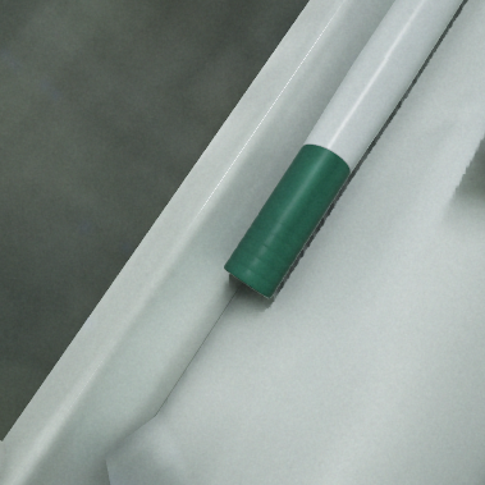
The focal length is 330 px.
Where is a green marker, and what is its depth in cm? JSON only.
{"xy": [370, 100], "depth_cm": 8.8}
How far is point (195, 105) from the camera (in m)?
0.392
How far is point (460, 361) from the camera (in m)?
0.055
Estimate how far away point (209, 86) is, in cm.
39.5
